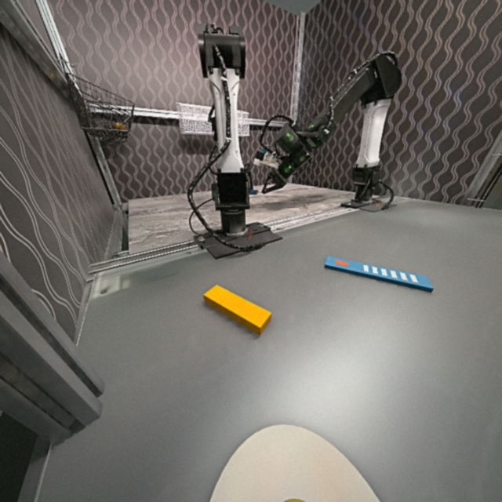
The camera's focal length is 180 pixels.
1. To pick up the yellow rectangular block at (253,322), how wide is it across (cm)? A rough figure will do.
3 centimeters
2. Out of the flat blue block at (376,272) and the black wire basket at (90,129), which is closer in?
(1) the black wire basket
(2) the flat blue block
2
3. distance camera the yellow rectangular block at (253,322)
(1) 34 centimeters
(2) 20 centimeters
2
